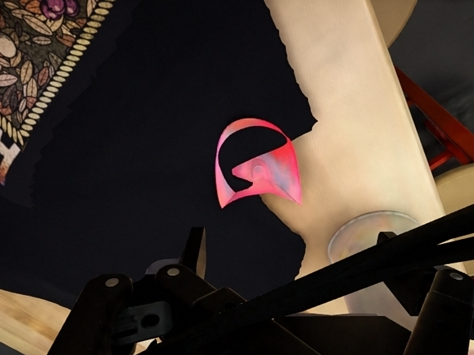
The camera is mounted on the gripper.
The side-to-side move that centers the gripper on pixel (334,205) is 3 inches to the right.
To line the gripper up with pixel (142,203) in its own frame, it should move 4 inches to the left and 1 inch down.
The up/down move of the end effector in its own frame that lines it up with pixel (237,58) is 4 inches up.
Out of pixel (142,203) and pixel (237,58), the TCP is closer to pixel (237,58).
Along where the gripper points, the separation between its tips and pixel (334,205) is 5 inches.
